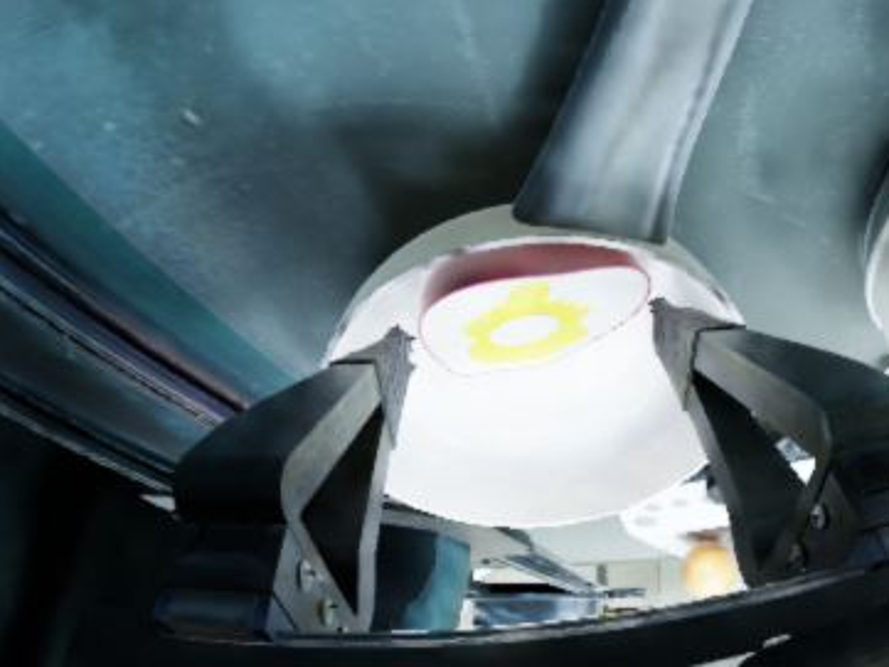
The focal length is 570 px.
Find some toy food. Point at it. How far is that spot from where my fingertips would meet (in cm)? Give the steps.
Where the fingertips would meet: at (532, 328), depth: about 15.1 cm
Toy food: at (513, 289), depth: about 11.2 cm
Ahead = object depth - fingertip depth = 11.2 - 15.1 = -3.9 cm
Right of the fingertips: about -0.5 cm
Down from the fingertips: about -0.6 cm
Total distance = sqrt(ahead^2 + right^2 + down^2) = sqrt((-3.9)^2 + (-0.5)^2 + (-0.6)^2) = 4.0 cm
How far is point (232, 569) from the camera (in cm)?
6.8
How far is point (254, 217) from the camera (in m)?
0.139
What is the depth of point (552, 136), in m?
0.099
